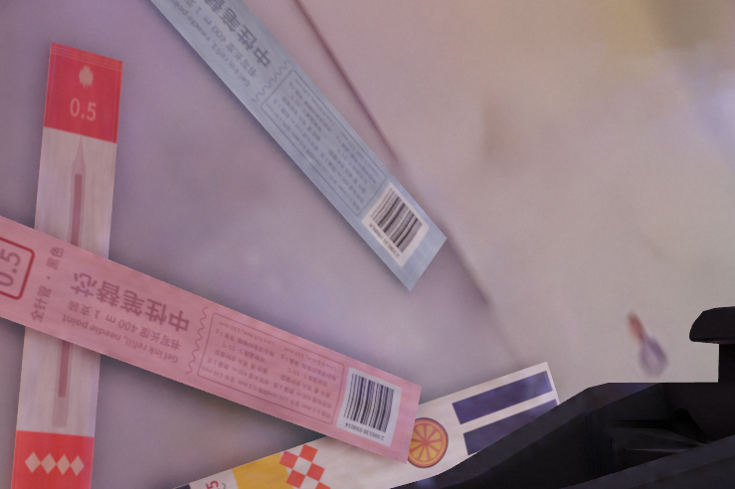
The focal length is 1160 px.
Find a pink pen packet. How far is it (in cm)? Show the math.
Location: (370, 405)
Endpoints: (162, 375), (192, 293)
Span in pixels = √((192 − 162)² + (375 − 293)²) = 87 px
Real span ≈ 2.8 cm
Depth = focal length × real span ÷ span in pixels = 1160 × 2.8 ÷ 87 = 37.3 cm
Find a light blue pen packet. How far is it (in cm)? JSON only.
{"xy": [295, 109], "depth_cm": 39.7}
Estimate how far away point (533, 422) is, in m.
0.176
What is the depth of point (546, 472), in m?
0.165
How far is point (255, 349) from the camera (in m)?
0.370
